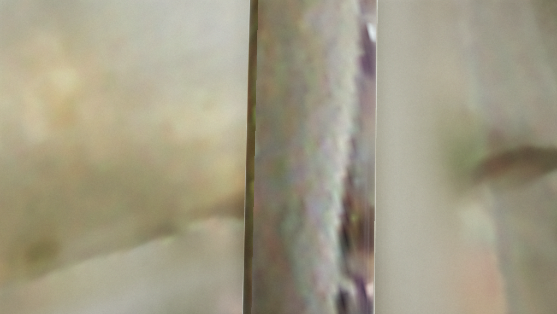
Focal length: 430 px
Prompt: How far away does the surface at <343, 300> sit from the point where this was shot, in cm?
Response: I'd estimate 10 centimeters.

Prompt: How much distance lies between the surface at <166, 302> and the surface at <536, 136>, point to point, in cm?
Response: I'd say 13 centimeters.

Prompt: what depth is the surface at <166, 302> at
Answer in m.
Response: It's roughly 0.13 meters from the lens.

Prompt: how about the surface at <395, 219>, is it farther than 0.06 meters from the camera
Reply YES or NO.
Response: YES

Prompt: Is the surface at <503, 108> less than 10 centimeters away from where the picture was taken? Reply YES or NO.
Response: NO

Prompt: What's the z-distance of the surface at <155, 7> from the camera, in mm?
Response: That's 155 millimeters.

